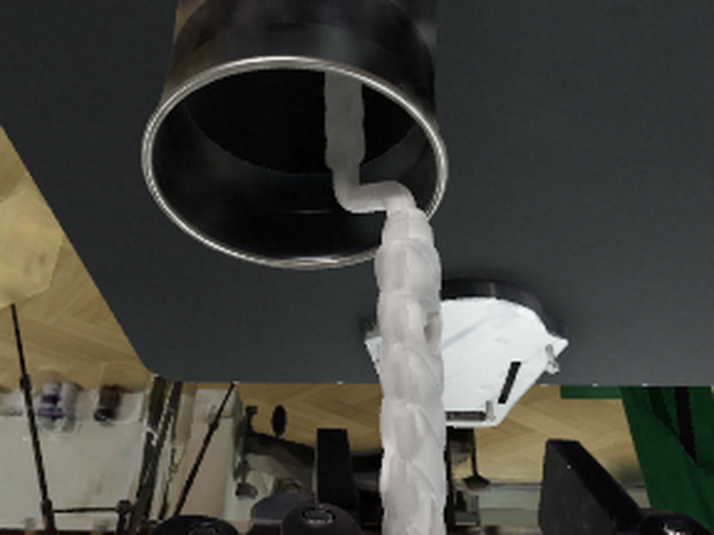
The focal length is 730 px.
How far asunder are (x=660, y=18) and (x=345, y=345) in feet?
1.405

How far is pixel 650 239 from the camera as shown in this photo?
598 millimetres

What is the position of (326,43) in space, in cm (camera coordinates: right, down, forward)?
(-0.8, -5.2, 17.3)

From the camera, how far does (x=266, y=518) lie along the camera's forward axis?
12.4 cm

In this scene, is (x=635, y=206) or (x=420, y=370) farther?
(x=635, y=206)

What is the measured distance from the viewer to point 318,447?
5.86 inches

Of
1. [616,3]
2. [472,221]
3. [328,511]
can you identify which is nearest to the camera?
[328,511]

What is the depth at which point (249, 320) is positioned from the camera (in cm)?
71.0

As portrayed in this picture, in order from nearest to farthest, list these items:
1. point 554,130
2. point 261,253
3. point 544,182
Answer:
point 261,253 < point 554,130 < point 544,182

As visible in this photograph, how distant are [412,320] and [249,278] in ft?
1.575

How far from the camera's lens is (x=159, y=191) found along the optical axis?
20.3 centimetres

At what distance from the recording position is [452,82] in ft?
1.533

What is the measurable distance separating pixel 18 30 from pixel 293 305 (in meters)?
0.343

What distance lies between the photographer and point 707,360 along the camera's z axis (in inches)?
30.02

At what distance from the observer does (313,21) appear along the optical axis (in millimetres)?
177

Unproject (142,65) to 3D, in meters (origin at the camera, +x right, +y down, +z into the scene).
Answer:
(-0.135, -0.127, 0.454)

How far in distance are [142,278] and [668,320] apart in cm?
48.8

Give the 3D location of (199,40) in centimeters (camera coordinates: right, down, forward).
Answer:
(-4.0, -5.7, 18.4)

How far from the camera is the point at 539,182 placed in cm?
54.3

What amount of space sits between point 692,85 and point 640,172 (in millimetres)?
79

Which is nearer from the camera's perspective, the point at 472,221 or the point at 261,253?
the point at 261,253

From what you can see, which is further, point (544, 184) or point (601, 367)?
point (601, 367)

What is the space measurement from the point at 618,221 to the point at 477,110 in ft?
0.555
